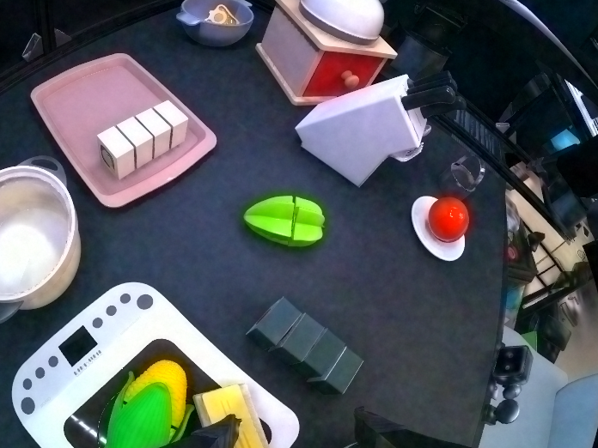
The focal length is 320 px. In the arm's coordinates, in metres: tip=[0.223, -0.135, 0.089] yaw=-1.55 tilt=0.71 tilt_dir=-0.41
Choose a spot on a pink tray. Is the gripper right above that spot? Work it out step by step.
Pink tray: at (75, 94)
Where the gripper would land: (256, 411)
Offset right in the picture ≈ -0.234 m
Offset up in the picture ≈ 0.305 m
Picture right, in the arm's axes = (cos(yaw), sin(yaw)) = (cos(-1.55), sin(-1.55)) = (0.021, -1.000)
Picture up, in the arm's axes = (-sin(yaw), cos(yaw)) = (1.000, 0.021)
Move = offset right × picture right + offset up × picture up = -0.234 × (0.021, -1.000) + 0.305 × (1.000, 0.021) = (0.300, 0.240) m
Goal = tip + move = (0.223, -0.135) + (0.300, 0.240) = (0.523, 0.105) m
Length of the move = √(0.300² + 0.240²) = 0.384 m
Lined up (within 0.02 m)? 0.384 ≥ 0.02, so no
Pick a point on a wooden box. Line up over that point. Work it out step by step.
Wooden box: at (312, 57)
Where the gripper would land: (256, 411)
Offset right in the picture ≈ 0.052 m
Offset up in the picture ≈ 0.389 m
Picture right, in the arm's axes = (cos(yaw), sin(yaw)) = (cos(-1.55), sin(-1.55)) = (0.021, -1.000)
Picture up, in the arm's axes = (-sin(yaw), cos(yaw)) = (1.000, 0.021)
Move = offset right × picture right + offset up × picture up = 0.052 × (0.021, -1.000) + 0.389 × (1.000, 0.021) = (0.390, -0.044) m
Goal = tip + move = (0.223, -0.135) + (0.390, -0.044) = (0.613, -0.179) m
Length of the move = √(0.390² + (-0.044)²) = 0.392 m
Lined up before the move (within 0.02 m)? 0.392 ≥ 0.02, so no
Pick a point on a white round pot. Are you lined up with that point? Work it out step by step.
White round pot: at (21, 208)
Where the gripper would land: (256, 411)
Offset right in the picture ≈ -0.225 m
Offset up in the picture ≈ 0.140 m
Picture right, in the arm's axes = (cos(yaw), sin(yaw)) = (cos(-1.55), sin(-1.55)) = (0.021, -1.000)
Picture up, in the arm's axes = (-sin(yaw), cos(yaw)) = (1.000, 0.021)
Move = offset right × picture right + offset up × picture up = -0.225 × (0.021, -1.000) + 0.140 × (1.000, 0.021) = (0.135, 0.228) m
Goal = tip + move = (0.223, -0.135) + (0.135, 0.228) = (0.358, 0.093) m
Length of the move = √(0.135² + 0.228²) = 0.265 m
Lined up (within 0.02 m)? 0.265 ≥ 0.02, so no
